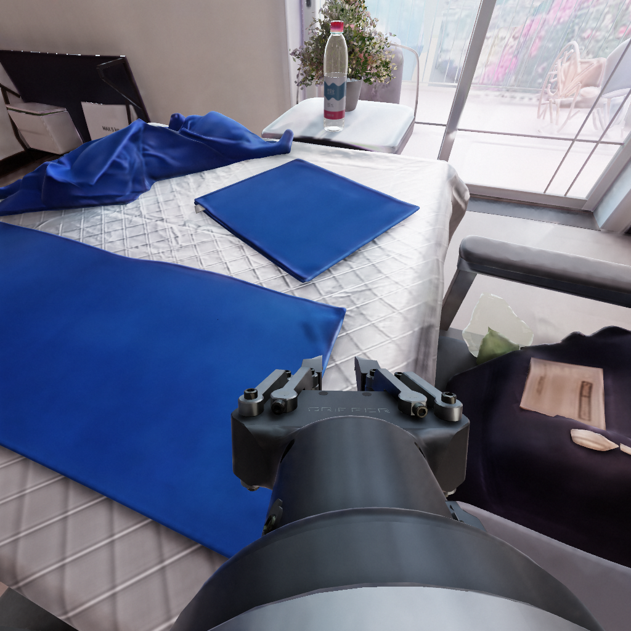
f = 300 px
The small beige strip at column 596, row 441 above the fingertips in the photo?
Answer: No.
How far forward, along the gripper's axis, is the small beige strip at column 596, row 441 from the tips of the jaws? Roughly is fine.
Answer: 13 centimetres.
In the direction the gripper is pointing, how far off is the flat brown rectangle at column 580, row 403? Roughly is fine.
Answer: 20 centimetres.
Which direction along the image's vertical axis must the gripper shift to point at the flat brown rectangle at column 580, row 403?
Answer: Down.
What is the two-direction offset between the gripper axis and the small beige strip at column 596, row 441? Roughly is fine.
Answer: Right by 33 centimetres, down by 14 centimetres.
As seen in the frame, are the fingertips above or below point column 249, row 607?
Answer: Above.
